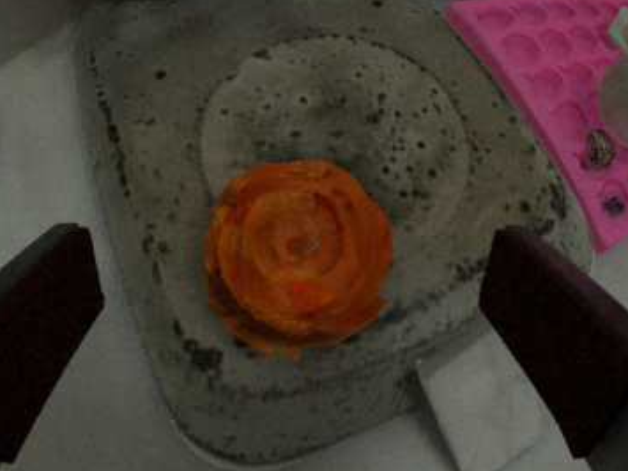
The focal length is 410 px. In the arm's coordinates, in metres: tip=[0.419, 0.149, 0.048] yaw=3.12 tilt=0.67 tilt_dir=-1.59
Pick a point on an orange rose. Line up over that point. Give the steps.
Orange rose: pixel (259, 314)
Going straight down, the gripper lands at: (290, 294)
Error right in the image ≈ -0.009 m
Error up in the image ≈ -0.005 m
Image right, in the arm's axes = (cos(yaw), sin(yaw)) = (cos(3.12), sin(3.12)) = (-1.000, 0.022)
Image up, in the arm's axes = (-sin(yaw), cos(yaw)) = (-0.022, -1.000)
Move = error right × image right + error up × image up = -0.009 × (-1.000, 0.022) + (-0.005) × (-0.022, -1.000) = (0.009, 0.005) m
Target = tip + move = (0.419, 0.149) + (0.009, 0.005) = (0.428, 0.154) m
Length of the move = √(0.009² + 0.005²) = 0.010 m
Lined up before the move (within 0.02 m)? 0.010 < 0.02, so yes
